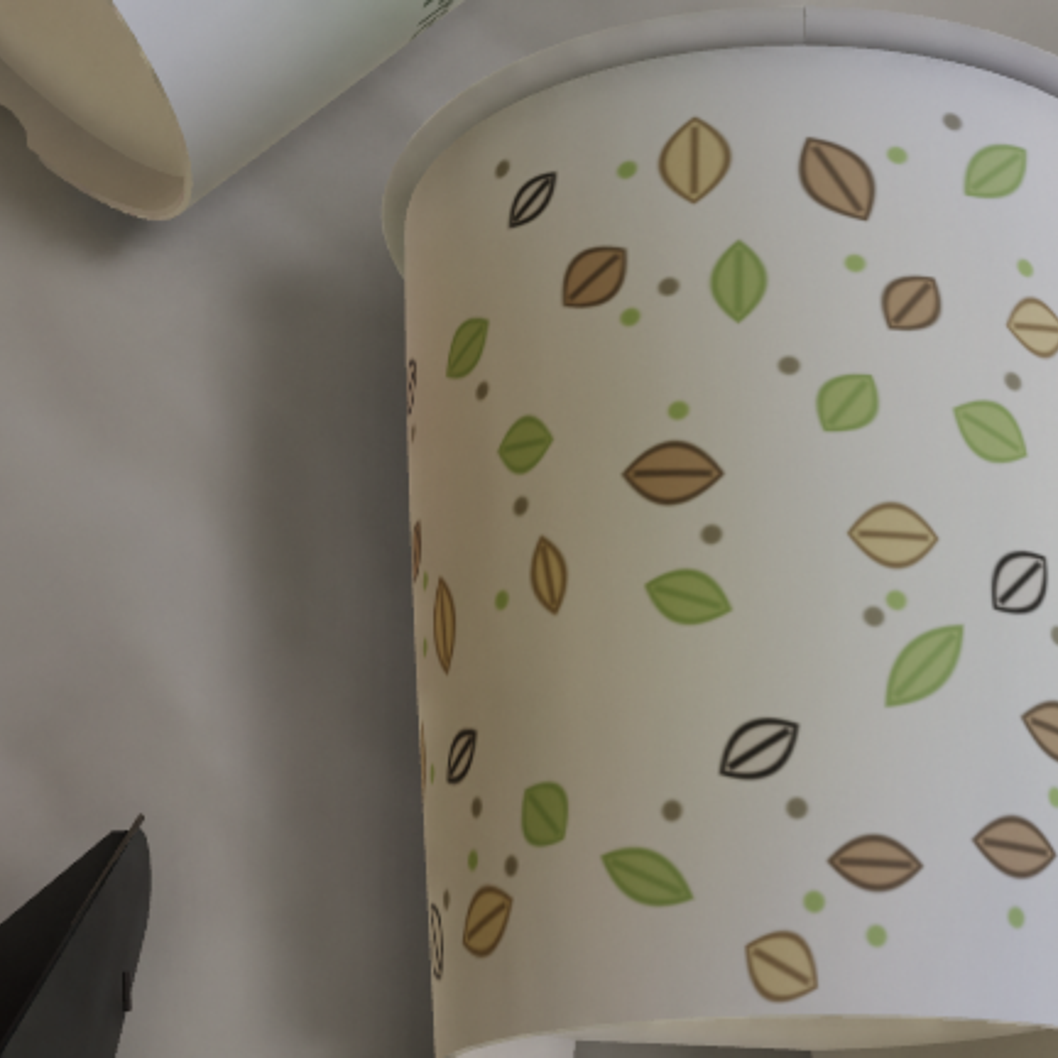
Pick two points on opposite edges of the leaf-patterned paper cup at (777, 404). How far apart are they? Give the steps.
Real size ≈ 7.2 cm
Opposite edges: (777, 7), (777, 1047)
Size in the image = 1047 - 7 = 1040 px
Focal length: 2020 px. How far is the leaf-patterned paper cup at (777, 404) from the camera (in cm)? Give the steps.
Distance from the camera = focal length * real size / size in the image = 2020 * 7.2 / 1040 = 14.0 cm
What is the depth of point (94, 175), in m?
0.190
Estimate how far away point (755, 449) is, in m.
0.138
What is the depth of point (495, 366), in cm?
14.9
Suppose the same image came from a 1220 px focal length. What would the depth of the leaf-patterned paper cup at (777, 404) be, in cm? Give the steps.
Distance from the camera = focal length * real size / size in the image = 1220 * 7.2 / 1040 = 8.4 cm
